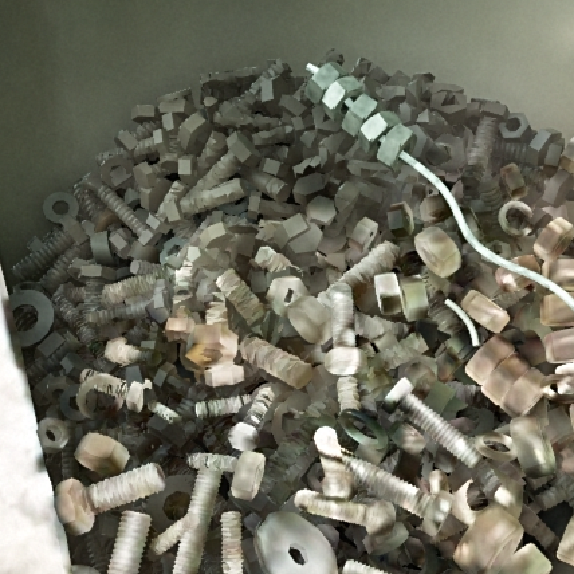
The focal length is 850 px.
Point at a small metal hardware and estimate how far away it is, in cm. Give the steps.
Location: (230, 309)
Edge pixels: (240, 225), (257, 386)
Size in the image = sqrt((257 - 240)**2 + (386 - 225)**2) = 162 px
Real size ~ 5.9 cm
Depth = focal length * real size / size in the image = 850 * 5.9 / 162 = 31.0 cm
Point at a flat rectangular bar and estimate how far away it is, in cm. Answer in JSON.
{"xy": [6, 569], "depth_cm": 27.3}
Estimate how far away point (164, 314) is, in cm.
31.2
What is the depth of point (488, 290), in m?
0.299
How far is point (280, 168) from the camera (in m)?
0.317
